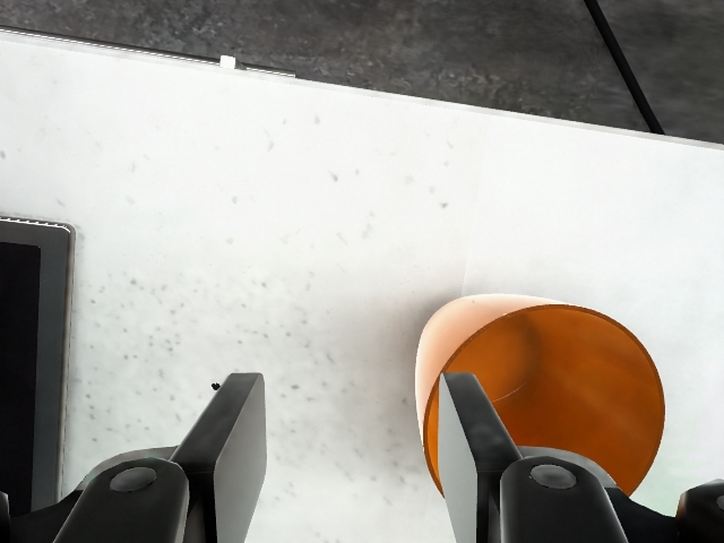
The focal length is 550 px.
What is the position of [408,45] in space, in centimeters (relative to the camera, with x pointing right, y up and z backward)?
(9.1, 43.6, -106.8)

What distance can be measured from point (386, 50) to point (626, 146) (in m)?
0.907

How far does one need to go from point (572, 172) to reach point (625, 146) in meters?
0.025

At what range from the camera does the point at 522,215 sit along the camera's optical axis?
0.241m

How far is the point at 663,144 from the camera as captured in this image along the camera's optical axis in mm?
242

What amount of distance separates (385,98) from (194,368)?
140mm

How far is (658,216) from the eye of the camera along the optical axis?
0.248 m

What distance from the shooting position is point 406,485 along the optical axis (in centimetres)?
25.8

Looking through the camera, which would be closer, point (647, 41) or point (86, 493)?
point (86, 493)

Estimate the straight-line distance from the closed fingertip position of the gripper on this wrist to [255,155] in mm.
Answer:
144

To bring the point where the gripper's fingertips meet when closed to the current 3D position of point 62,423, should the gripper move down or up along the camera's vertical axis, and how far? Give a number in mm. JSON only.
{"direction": "down", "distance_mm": 34}

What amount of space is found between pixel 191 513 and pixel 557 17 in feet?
3.991

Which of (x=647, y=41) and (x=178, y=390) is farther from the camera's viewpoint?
(x=647, y=41)

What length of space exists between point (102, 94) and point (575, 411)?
222 mm

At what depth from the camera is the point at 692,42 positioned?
112.1 centimetres

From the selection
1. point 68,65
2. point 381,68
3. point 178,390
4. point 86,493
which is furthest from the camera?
point 381,68

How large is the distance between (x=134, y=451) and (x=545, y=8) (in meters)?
1.203

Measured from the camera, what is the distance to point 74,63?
213 millimetres

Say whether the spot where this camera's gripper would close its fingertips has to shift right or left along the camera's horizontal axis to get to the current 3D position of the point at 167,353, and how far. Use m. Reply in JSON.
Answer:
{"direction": "left", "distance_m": 0.081}

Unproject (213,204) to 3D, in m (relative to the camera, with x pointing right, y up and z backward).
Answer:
(-0.061, 0.028, -0.228)

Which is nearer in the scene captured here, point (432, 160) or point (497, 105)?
point (432, 160)

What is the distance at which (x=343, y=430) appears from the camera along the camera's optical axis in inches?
9.84

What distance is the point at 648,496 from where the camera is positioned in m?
0.272

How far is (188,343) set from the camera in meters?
0.236

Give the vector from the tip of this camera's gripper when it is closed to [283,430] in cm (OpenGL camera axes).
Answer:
(-3.3, -4.1, -13.6)

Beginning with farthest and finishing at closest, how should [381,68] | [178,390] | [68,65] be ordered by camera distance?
[381,68], [178,390], [68,65]

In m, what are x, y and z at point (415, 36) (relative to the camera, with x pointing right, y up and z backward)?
(0.104, 0.453, -1.066)
